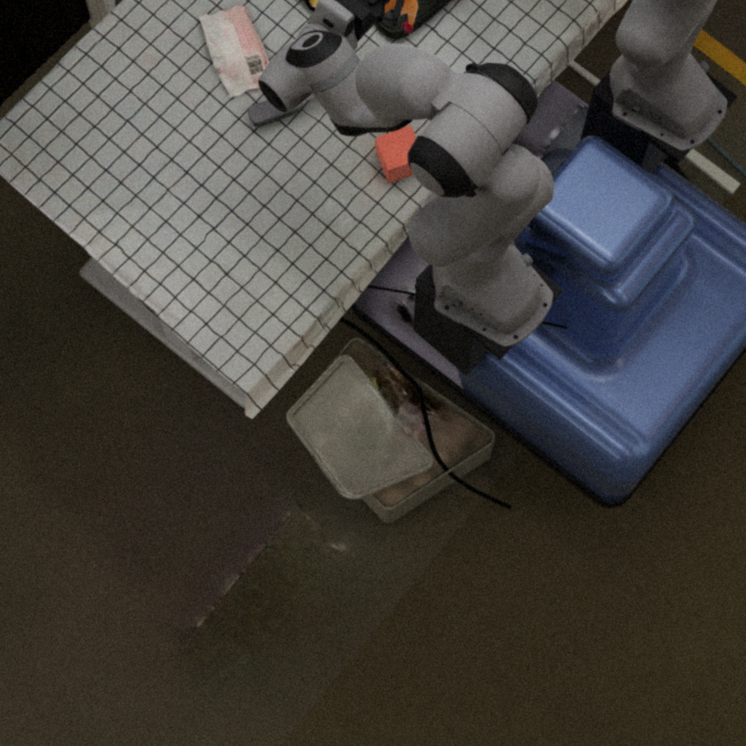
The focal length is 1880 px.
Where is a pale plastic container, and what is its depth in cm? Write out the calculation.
Pixel: (342, 449)
Opposite edges: (312, 384), (393, 484)
Size in pixels = sqrt((393 - 312)^2 + (484 - 384)^2) = 129 px
Real size ≈ 27.0 cm
Depth = focal length * real size / size in pixels = 1880 * 27.0 / 129 = 393.5 cm
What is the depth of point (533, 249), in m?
3.502
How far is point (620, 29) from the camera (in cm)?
312.7
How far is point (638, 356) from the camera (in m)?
3.698
